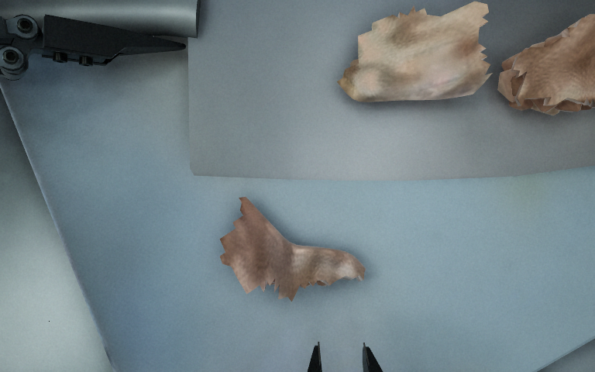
Quick check: fingertips to the point at column 108, row 234, along the approach axis, how far? Answer in a sentence.
Answer:
Along the gripper's pointing direction, the point at column 108, row 234 lies ahead of the fingertips by 2.9in.
how far is the hand from the point at column 235, row 260 at the finger tips
Answer in a sentence.
Answer:
Measured at the fingertips, my distance to the point at column 235, row 260 is 2.2in.
pointing at the point at column 533, row 346: required horizontal and vertical move
Answer in a sentence.
Answer:
For the TCP to aim directly at the point at column 533, row 346, the required in-plane correction is 3.6in to the right and 1.8in down.
Tell me the sideways distance I'd have to cover to line up with the point at column 108, row 234. Answer in a sentence.
Answer:
For the fingers to line up with the point at column 108, row 234, the hand should shift 3.9in to the left.
the depth at the point at column 533, row 346? Answer in a sentence.
Answer:
The distance between the lens and the point at column 533, row 346 is 8.1in.
